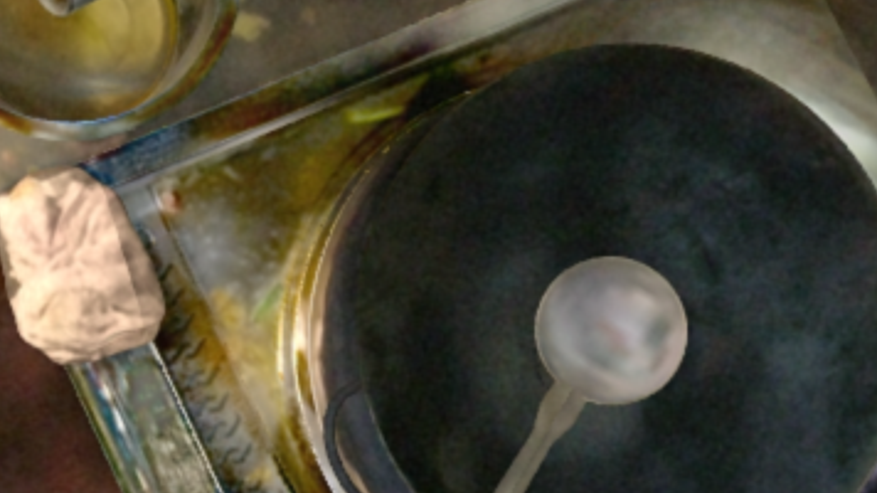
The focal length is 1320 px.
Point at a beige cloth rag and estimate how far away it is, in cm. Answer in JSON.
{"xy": [52, 257], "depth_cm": 111.1}
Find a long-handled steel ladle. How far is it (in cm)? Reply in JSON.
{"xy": [639, 346], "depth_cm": 107.4}
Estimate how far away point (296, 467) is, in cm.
117.8
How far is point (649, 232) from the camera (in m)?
1.14
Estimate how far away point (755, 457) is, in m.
1.10
